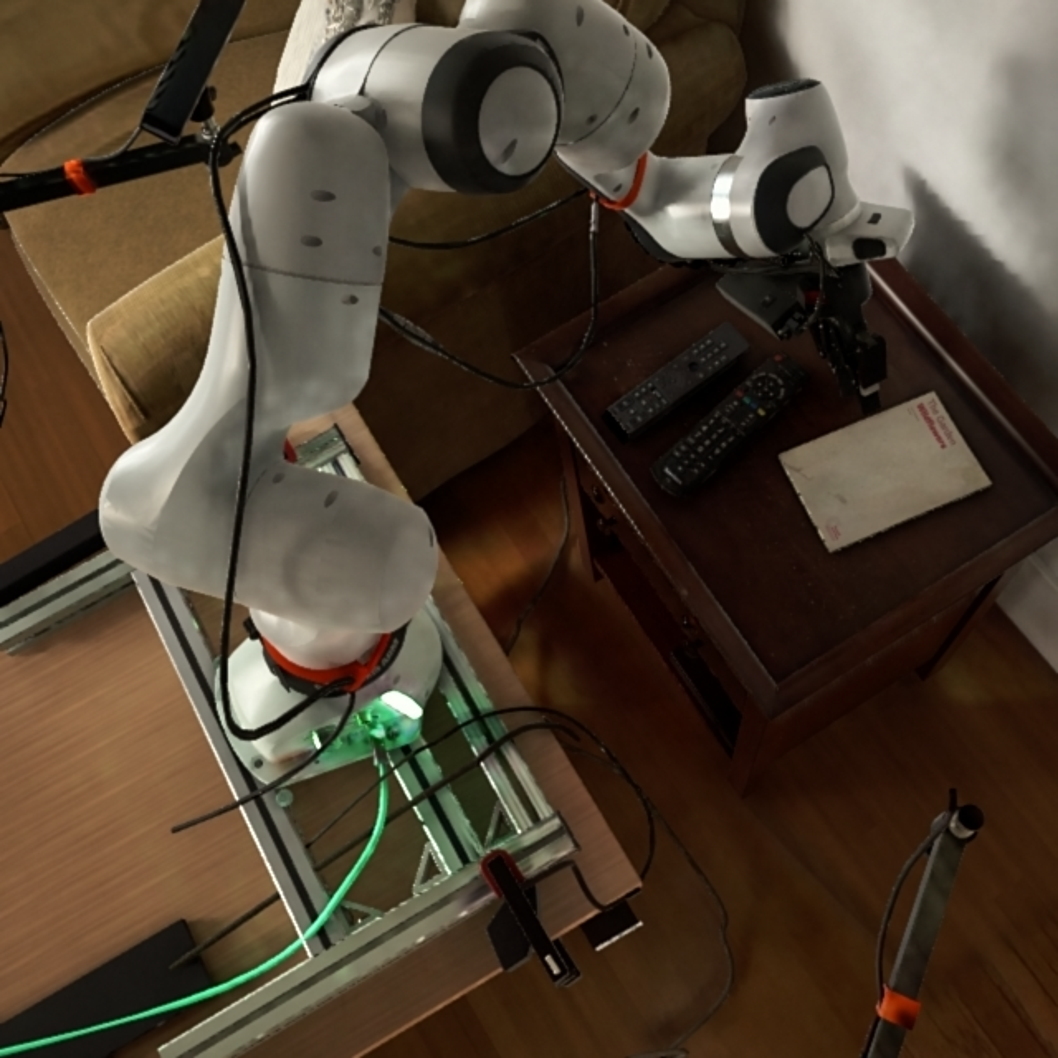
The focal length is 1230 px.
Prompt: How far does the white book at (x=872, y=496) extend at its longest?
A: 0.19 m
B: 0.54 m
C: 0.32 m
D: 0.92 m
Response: A

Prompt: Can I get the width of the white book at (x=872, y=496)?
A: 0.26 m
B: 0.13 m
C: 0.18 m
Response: B

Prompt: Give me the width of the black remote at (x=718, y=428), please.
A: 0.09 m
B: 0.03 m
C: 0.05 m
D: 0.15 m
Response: C

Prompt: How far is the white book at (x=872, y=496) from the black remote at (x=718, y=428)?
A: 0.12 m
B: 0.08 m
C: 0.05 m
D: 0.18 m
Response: D

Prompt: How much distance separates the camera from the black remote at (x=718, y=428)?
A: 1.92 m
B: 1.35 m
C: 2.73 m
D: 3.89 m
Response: B

